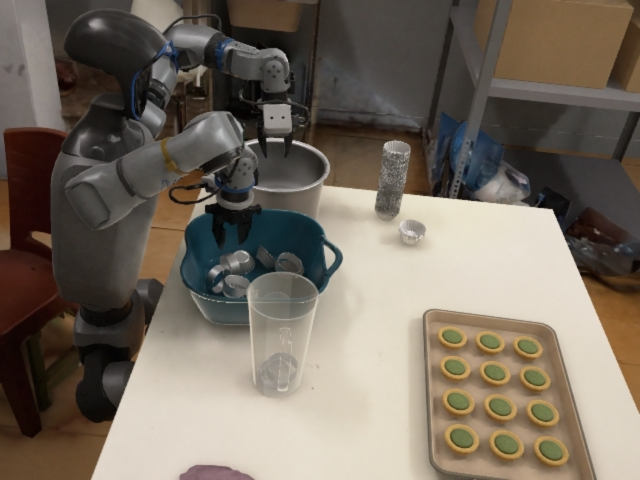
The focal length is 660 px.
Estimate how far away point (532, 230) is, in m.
1.425
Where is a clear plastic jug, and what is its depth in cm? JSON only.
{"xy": [279, 330], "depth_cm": 89.2}
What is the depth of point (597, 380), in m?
1.080
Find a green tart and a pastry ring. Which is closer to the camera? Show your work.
Green tart: pixel (535, 374), depth: about 105.2 cm
Pastry ring: pixel (217, 289), depth: about 117.1 cm
Compare the depths: 105.2 < 117.1
Answer: green tart
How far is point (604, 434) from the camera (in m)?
0.991
